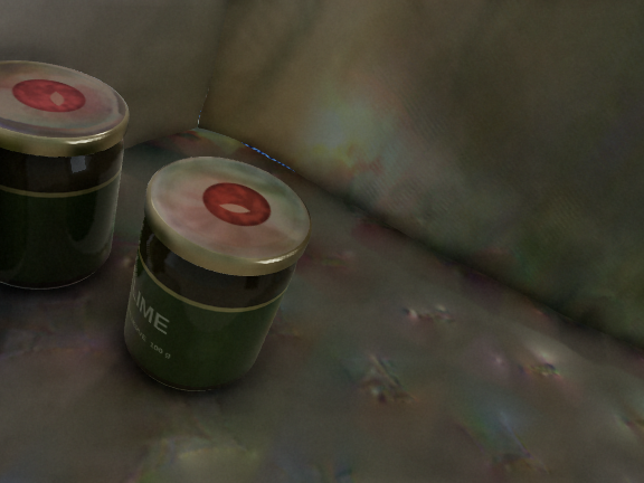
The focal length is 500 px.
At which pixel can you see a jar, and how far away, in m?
[204,328], 0.144 m

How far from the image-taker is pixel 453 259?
0.28 metres

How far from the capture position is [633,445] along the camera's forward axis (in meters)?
0.21

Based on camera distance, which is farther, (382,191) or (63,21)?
(382,191)

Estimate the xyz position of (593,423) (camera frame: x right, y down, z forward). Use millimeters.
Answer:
(115, 77, 215)

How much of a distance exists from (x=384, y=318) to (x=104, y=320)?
4.57 inches

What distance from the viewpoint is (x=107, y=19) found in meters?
0.20

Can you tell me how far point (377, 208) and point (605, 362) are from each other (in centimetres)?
14.1

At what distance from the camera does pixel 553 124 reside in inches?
9.56

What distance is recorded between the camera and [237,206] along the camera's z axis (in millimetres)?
146

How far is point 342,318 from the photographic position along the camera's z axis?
21.8cm

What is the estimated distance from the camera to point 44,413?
0.479ft

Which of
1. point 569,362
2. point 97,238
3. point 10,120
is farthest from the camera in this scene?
point 569,362

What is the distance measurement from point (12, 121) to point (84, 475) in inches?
3.93

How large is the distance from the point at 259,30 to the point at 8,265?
172 millimetres

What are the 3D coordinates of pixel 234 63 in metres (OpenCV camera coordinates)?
(-0.048, -0.098, 0.276)

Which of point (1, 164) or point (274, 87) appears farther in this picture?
point (274, 87)

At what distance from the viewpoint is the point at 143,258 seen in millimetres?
142
